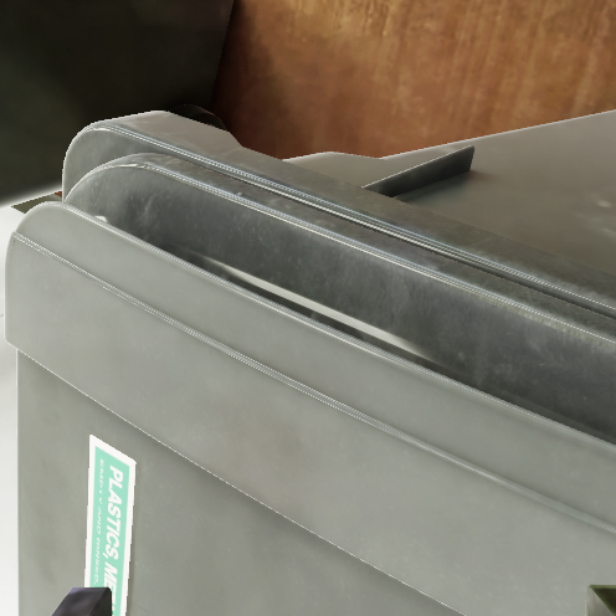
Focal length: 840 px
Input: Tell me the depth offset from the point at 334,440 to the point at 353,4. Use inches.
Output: 37.3 inches
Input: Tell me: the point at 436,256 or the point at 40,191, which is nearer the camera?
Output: the point at 436,256
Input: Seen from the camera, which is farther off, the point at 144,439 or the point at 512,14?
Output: the point at 512,14
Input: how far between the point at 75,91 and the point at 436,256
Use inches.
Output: 37.5 inches
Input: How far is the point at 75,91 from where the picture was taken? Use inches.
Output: 45.5 inches
